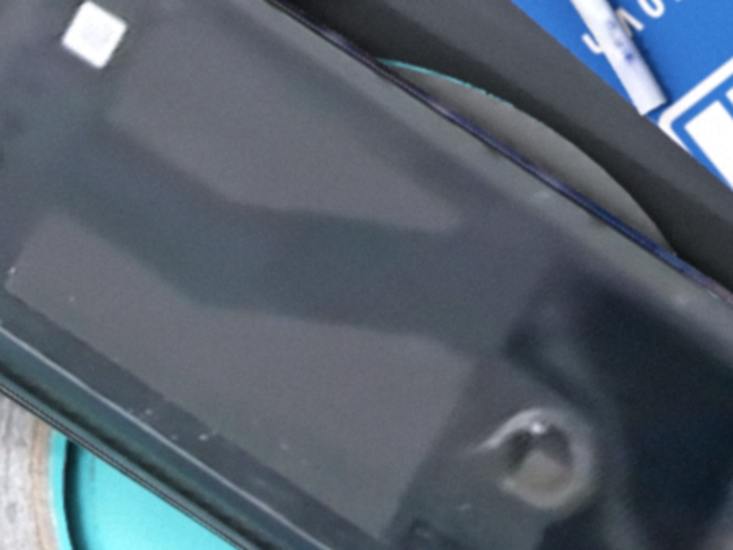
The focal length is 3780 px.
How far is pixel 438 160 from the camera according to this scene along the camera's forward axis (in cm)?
57.3

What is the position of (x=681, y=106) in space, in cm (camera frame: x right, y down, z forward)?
(5.0, -2.7, 60.3)

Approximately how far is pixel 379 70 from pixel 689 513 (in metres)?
0.081

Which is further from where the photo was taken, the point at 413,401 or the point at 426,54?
the point at 426,54

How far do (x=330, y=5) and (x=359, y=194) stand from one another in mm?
46

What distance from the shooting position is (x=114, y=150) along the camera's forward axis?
575mm

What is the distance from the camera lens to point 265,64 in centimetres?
57.6

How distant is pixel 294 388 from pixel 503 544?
39 millimetres

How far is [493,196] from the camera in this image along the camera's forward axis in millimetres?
572

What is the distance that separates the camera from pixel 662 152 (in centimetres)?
60.4

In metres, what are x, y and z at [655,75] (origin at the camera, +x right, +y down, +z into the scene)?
(0.046, -0.032, 0.603)

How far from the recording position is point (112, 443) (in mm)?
569

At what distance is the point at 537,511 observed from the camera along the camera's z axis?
0.565 m

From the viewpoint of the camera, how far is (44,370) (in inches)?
22.47

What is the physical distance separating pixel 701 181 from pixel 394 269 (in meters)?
0.061

